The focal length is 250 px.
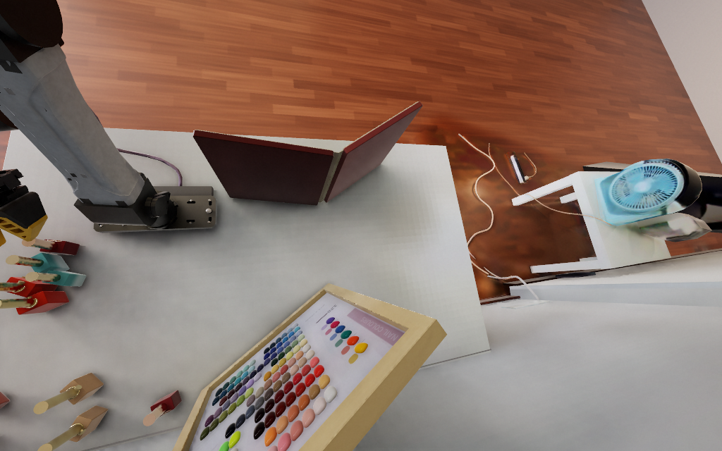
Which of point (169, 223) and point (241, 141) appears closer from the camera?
point (241, 141)

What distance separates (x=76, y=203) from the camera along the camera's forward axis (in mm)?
339

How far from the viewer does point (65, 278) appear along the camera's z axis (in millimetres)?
414

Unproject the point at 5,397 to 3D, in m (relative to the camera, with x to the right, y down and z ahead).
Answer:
(-0.554, 0.268, 0.385)

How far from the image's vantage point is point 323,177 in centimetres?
45.8

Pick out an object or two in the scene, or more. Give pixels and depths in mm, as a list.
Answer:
- wooden framed color chart (339,373): 247 mm
- nail sample book (271,177): 460 mm
- beige polish bottle (88,416): 386 mm
- turquoise polish bottle (54,260): 428 mm

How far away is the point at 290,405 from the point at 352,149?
34.7cm

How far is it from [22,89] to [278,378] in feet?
1.278

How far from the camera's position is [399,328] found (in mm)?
249

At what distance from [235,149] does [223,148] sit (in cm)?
1.7

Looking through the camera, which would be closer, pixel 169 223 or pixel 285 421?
pixel 285 421

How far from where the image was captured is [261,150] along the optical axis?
0.371 metres

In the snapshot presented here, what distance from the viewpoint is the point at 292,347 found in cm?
38.4

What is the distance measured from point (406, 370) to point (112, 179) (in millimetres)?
422

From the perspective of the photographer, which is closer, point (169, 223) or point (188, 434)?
point (188, 434)

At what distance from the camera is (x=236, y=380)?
1.311 ft

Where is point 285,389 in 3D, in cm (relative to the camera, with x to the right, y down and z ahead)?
(-8.6, 18.6, 27.9)

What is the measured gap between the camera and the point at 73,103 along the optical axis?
0.857 ft
